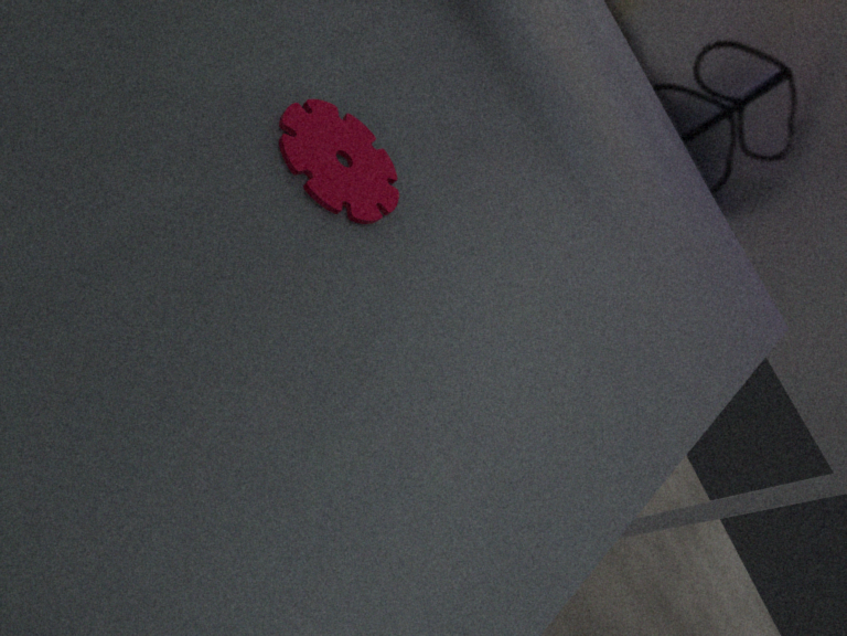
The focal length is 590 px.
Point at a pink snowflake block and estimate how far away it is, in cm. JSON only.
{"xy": [308, 138], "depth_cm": 13.3}
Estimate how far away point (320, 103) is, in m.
0.142
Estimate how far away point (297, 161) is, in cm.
12.7
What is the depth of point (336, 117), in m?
0.144
